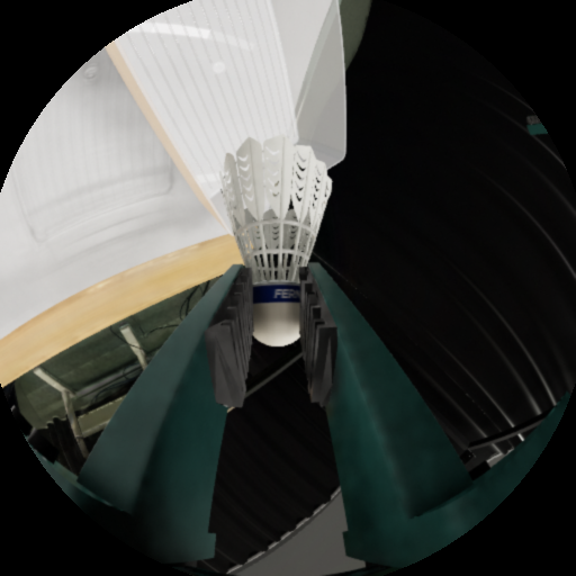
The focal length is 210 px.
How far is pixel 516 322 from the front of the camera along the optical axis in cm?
55.3

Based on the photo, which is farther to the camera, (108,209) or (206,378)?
(108,209)

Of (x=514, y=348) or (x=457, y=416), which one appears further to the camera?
(x=457, y=416)

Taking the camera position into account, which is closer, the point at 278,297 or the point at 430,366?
the point at 278,297

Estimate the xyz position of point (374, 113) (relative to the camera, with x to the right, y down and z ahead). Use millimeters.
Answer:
(437, -889, 733)

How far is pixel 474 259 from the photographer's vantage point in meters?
0.691

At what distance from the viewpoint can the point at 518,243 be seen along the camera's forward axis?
489 millimetres

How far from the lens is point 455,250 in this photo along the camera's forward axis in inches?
29.05

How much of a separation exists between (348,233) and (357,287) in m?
0.317

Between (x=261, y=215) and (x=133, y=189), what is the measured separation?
158mm

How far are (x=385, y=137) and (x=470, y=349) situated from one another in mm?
1180

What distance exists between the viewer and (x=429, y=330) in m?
0.918

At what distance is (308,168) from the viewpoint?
0.245 ft

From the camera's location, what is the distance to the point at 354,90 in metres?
0.740

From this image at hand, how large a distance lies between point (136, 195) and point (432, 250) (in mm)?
1104

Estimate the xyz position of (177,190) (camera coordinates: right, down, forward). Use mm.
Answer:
(-111, -98, 174)

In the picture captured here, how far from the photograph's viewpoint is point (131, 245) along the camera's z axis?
0.172 m
